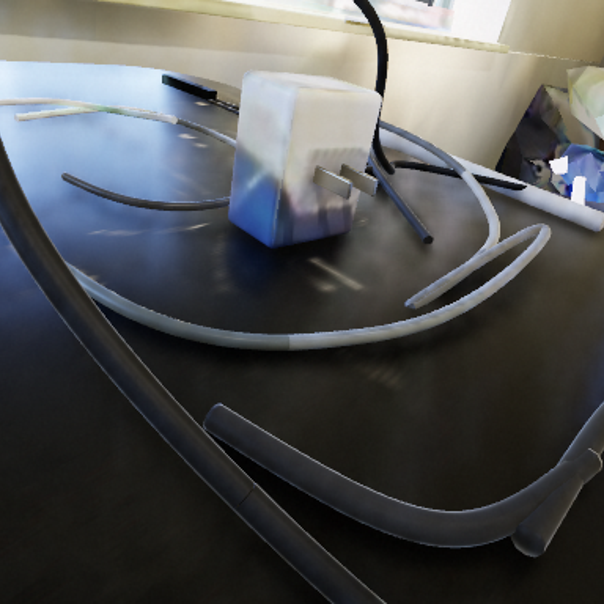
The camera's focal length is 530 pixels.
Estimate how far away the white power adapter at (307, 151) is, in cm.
17.9
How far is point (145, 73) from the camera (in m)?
0.425
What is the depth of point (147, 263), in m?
0.163
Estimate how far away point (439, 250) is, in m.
0.216
